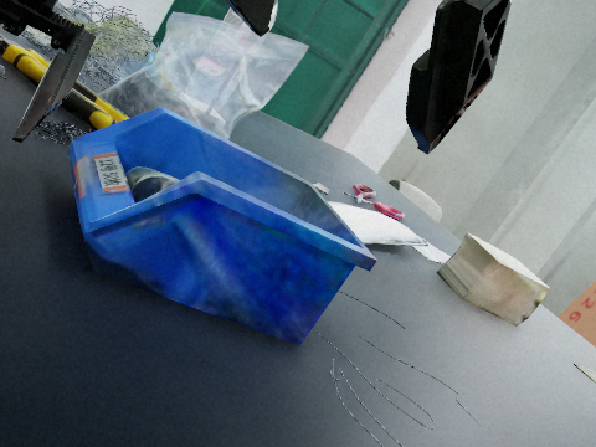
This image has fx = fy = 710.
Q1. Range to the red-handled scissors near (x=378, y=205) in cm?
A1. 115.4 centimetres

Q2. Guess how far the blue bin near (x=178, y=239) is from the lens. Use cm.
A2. 42.0 centimetres

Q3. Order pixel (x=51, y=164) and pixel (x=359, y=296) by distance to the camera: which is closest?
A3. pixel (x=51, y=164)

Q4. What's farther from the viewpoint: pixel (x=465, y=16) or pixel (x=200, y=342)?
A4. pixel (x=200, y=342)

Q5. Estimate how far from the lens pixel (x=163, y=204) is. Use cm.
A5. 40.7 centimetres

